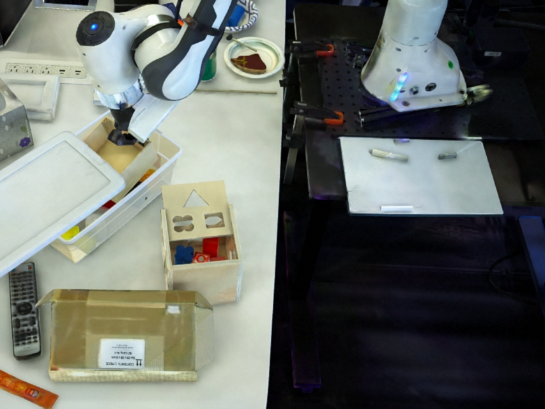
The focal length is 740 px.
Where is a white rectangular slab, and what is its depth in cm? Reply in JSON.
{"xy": [446, 187], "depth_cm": 145.8}
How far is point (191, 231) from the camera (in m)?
1.391
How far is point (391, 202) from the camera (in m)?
1.427
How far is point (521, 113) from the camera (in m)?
1.591
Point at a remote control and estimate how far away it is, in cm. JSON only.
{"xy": [25, 350], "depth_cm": 134.1}
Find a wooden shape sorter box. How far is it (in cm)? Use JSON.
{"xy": [207, 282], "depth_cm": 137.8}
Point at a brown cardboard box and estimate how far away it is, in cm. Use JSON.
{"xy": [122, 334], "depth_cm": 130.2}
